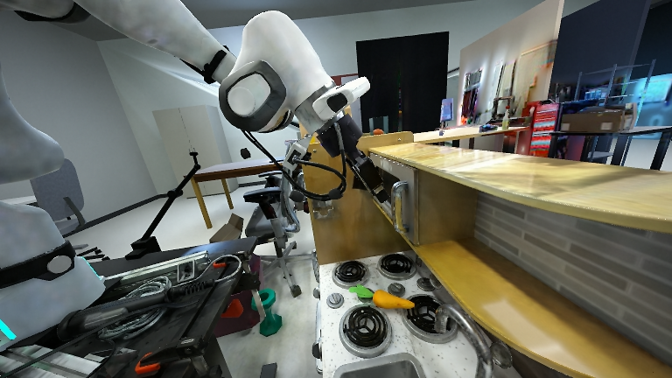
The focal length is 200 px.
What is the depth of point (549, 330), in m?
0.229
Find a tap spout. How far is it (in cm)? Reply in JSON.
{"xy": [483, 367], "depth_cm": 27.9}
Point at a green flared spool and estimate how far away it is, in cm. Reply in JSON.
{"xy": [269, 297], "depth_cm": 110.1}
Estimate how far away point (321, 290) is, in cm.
64.5
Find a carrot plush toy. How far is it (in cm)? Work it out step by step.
Position in the image: (393, 302)
Opposite edges: (350, 287), (406, 308)
Span in the image = √((406 - 350)² + (308 - 287)²) = 60 px
Real span ≈ 16.0 cm
Distance = focal length · real span / span in the image = 200 · 16.0 / 60 = 53.3 cm
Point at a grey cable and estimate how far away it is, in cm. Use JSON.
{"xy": [107, 331], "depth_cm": 39.2}
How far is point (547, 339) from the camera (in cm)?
22.0
